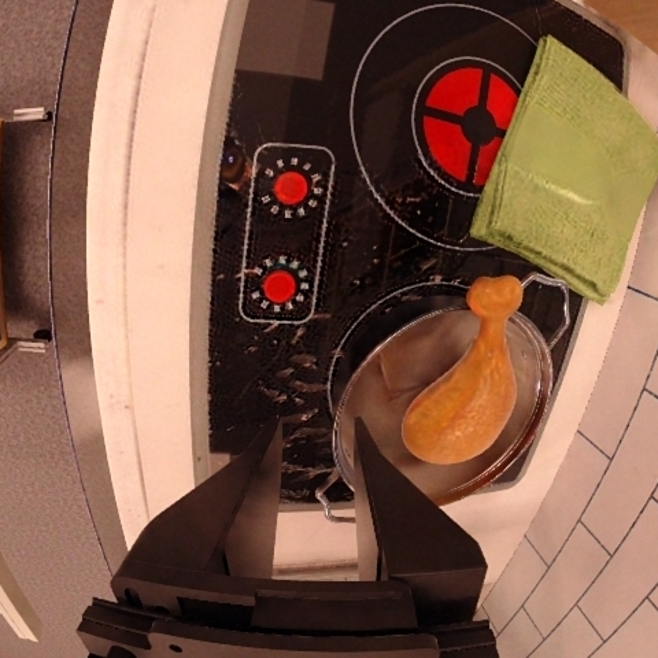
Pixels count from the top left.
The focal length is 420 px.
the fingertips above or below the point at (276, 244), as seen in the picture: Below.
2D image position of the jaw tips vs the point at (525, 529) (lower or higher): Higher.
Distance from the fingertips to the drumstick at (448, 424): 0.05 m.
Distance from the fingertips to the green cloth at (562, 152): 0.16 m.
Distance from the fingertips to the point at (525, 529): 0.23 m.
